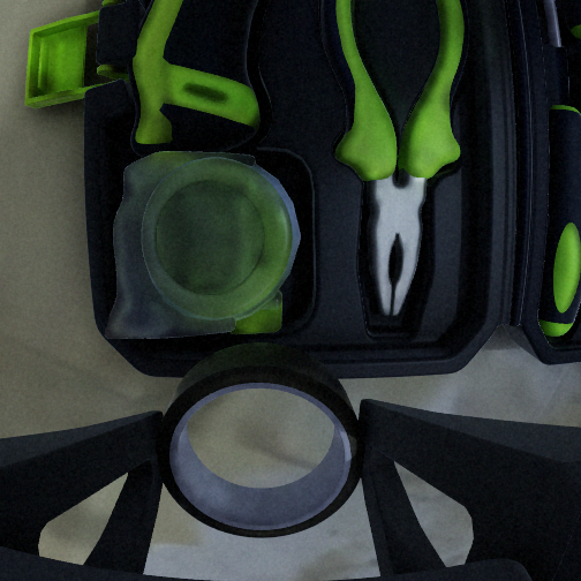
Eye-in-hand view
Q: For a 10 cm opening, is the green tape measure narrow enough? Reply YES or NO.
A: YES.
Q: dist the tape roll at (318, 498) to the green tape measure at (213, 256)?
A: About 8.0 cm.
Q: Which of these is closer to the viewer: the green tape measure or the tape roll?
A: The tape roll.
